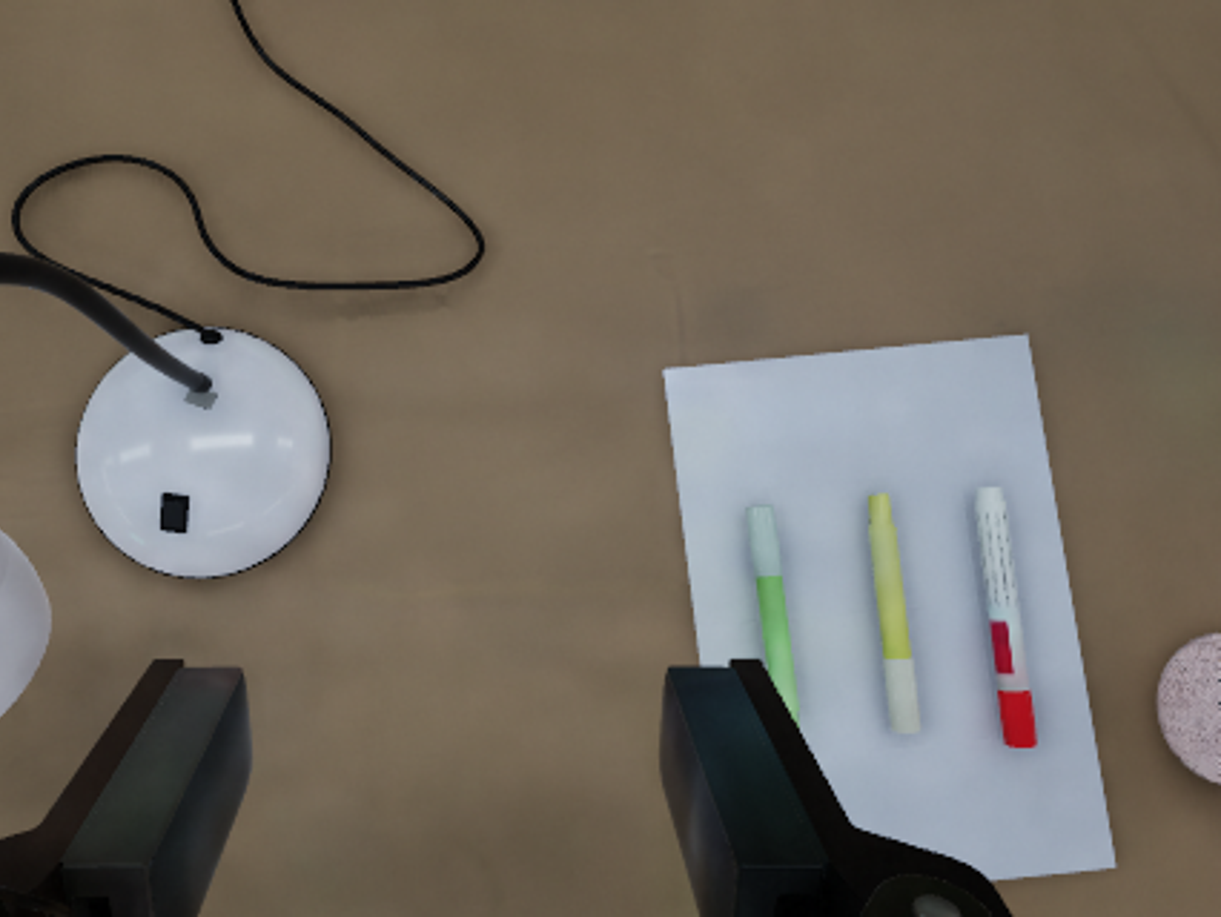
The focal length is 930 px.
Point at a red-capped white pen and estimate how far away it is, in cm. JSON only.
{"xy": [996, 594], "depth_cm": 51.1}
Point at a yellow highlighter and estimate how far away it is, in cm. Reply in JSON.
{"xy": [889, 611], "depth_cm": 50.8}
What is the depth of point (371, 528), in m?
0.527
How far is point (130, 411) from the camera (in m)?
0.497
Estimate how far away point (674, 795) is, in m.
0.133
